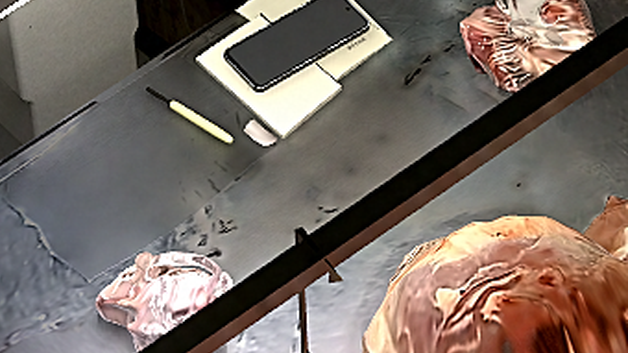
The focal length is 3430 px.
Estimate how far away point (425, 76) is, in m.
4.057
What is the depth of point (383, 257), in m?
3.910
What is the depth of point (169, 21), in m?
4.496
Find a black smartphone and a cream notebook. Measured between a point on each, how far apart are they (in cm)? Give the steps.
Black smartphone: pixel (301, 48), depth ≈ 408.3 cm
Cream notebook: pixel (303, 93), depth ≈ 405.5 cm
Gap across the image ≈ 5.5 cm
Depth gap = 408.3 − 405.5 = 2.8 cm
Straight-line distance = √(gap across the image² + depth gap²) = √(5.5² + 2.8²) = 6.2 cm
